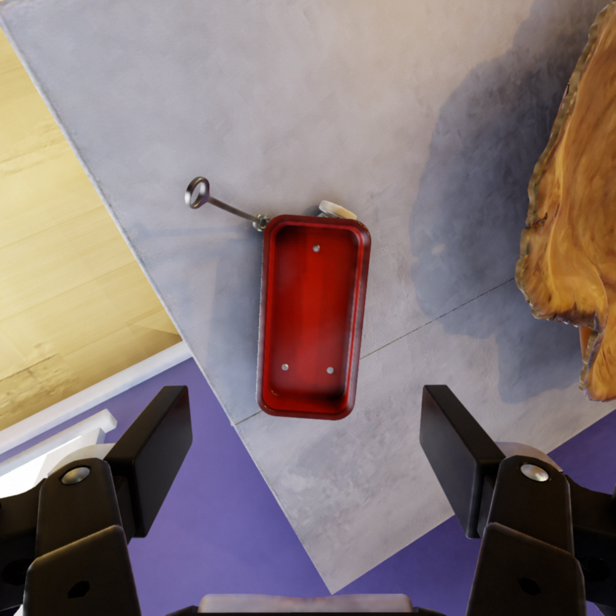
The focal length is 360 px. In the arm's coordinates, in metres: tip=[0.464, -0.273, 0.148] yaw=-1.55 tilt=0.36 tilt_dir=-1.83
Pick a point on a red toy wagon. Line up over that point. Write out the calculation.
Red toy wagon: pixel (295, 374)
Spot straight below the gripper: (265, 331)
Error right in the image ≈ 0.016 m
Error up in the image ≈ -0.030 m
Image right, in the arm's axes = (cos(yaw), sin(yaw)) = (cos(-1.55), sin(-1.55)) = (0.021, -1.000)
Image up, in the arm's axes = (-sin(yaw), cos(yaw)) = (1.000, 0.021)
Move = error right × image right + error up × image up = 0.016 × (0.021, -1.000) + (-0.030) × (1.000, 0.021) = (-0.030, -0.017) m
New position = tip + move = (0.464, -0.273) + (-0.030, -0.017) = (0.434, -0.290) m
Distance to move = √((-0.030)² + (-0.017)²) = 0.034 m
Lined up to begin with (within 0.02 m)? 0.034 ≥ 0.02, so no
